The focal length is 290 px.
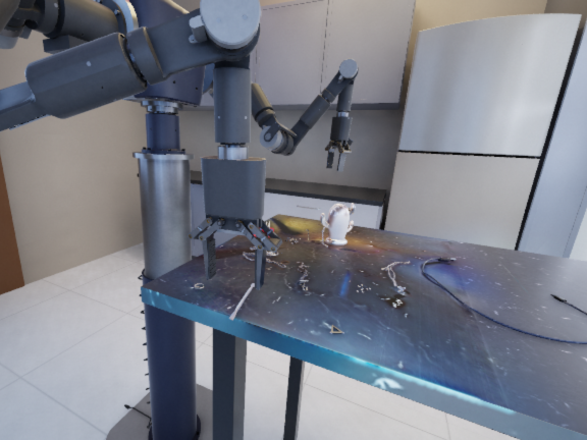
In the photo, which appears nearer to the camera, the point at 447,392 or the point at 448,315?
the point at 447,392

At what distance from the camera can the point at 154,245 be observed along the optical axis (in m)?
0.862

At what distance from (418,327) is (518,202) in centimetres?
153.8

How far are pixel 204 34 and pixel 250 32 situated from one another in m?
0.051

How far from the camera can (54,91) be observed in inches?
10.29

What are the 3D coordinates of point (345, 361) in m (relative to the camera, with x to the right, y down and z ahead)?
(0.066, 0.187, 0.387)

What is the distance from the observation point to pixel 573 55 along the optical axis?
1525mm

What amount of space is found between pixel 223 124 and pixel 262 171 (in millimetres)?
76

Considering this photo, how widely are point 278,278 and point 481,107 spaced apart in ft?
4.975

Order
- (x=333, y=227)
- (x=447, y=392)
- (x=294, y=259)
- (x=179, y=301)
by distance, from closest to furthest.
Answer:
(x=447, y=392)
(x=179, y=301)
(x=294, y=259)
(x=333, y=227)

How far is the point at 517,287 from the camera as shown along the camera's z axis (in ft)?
2.129

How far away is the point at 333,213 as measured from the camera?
0.787 m

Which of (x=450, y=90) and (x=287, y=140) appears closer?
(x=287, y=140)

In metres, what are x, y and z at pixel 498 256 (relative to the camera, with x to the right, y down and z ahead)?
(0.541, 0.098, 0.839)

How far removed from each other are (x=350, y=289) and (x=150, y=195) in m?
0.637

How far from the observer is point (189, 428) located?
1091 mm

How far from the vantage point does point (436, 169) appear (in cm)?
167.5

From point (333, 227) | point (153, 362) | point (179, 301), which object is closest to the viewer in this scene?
point (179, 301)

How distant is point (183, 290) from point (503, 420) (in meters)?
0.462

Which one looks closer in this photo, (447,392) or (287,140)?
(447,392)

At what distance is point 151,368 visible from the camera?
0.983 m

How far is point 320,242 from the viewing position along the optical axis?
0.821 meters

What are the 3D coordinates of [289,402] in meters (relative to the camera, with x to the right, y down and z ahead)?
(-0.023, 0.751, 1.174)
